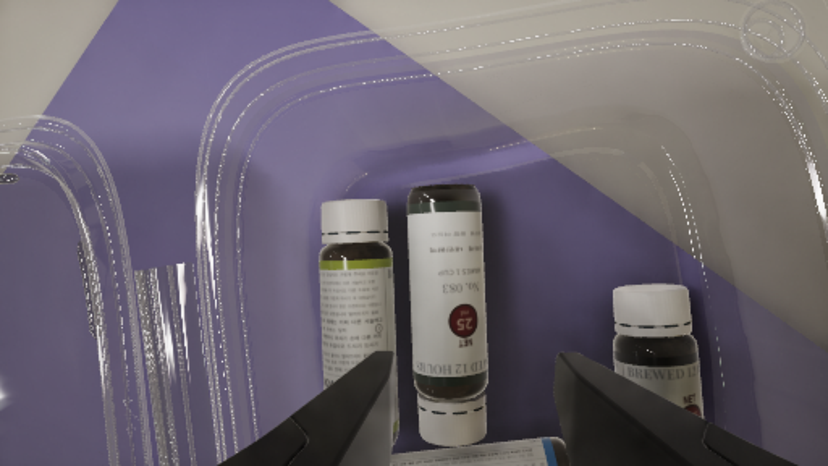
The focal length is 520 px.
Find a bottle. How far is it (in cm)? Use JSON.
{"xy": [447, 327], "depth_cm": 15.7}
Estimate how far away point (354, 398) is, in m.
0.081
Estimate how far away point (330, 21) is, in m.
0.189
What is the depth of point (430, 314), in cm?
15.9
